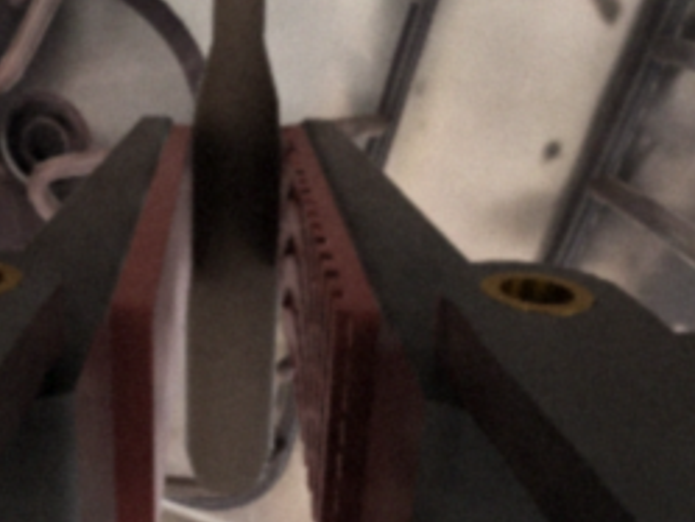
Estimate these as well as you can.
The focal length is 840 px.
Seen from the camera, the dark handled awl at x=230, y=442 lies at a depth of 13.2 centimeters.
Seen from the camera, the spot at x=277, y=154 lies at a depth of 12.2 centimeters.
Seen from the camera, the spot at x=347, y=65 lies at a depth of 24.5 centimeters.
Seen from the camera, the spot at x=668, y=487 lies at a depth of 3.2 centimeters.
Seen from the camera, the spot at x=266, y=392 lies at a depth of 13.2 centimeters.
Seen from the camera, the spot at x=601, y=389 lies at a depth of 3.9 centimeters.
From the dark handled awl at x=230, y=442 to the spot at x=266, y=392 it is 1.0 centimeters.
